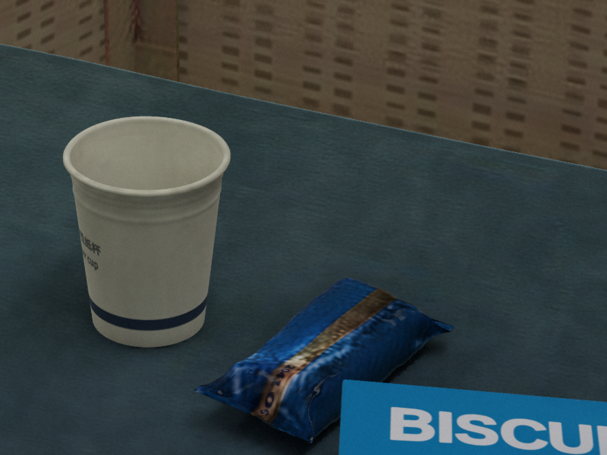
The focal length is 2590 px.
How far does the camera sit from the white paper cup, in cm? 118.0
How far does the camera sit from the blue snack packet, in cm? 109.4
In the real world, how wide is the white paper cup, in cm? 6.1
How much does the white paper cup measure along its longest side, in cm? 10.4
